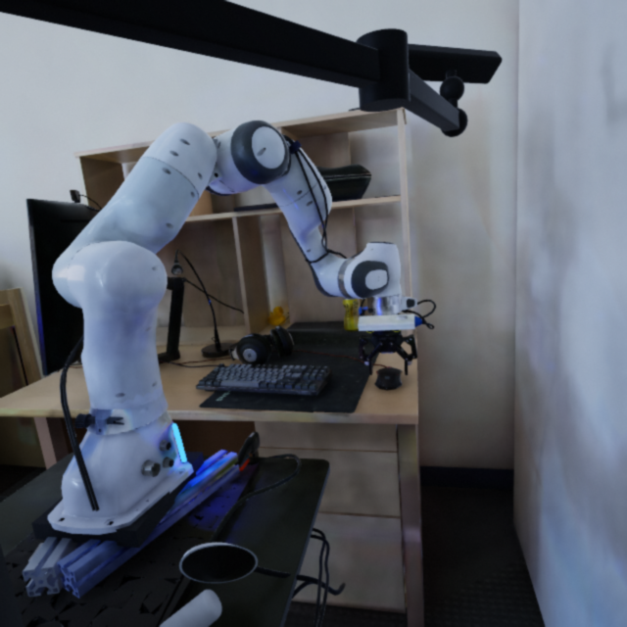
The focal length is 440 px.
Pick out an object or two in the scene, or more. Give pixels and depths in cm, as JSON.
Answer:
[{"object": "black headphones", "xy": [248, 346], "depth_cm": 133.1}, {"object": "yellow drink can", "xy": [350, 310], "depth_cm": 158.2}]

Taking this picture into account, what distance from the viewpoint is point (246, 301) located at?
162.4 cm

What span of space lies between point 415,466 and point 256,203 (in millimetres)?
1201

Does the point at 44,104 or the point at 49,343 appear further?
the point at 44,104

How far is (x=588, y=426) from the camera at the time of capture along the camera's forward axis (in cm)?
85.6

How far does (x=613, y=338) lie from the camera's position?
72.7cm

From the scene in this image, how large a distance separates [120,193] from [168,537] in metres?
0.531

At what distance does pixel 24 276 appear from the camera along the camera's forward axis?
215.2cm

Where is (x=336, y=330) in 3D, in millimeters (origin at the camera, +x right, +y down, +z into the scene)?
(86, 64, 1639)

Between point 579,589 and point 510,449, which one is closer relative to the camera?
point 579,589

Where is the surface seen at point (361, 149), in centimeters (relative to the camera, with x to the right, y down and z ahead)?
(18.3, -63.2, 168.0)

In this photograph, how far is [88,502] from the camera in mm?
613

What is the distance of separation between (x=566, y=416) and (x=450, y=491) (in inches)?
41.20

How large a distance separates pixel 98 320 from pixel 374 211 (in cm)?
130.4

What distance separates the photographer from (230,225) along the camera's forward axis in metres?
1.812

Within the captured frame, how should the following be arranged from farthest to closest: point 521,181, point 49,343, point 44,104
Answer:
point 44,104
point 521,181
point 49,343

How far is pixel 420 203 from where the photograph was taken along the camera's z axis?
1677 mm

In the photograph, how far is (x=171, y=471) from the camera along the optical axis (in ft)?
2.343
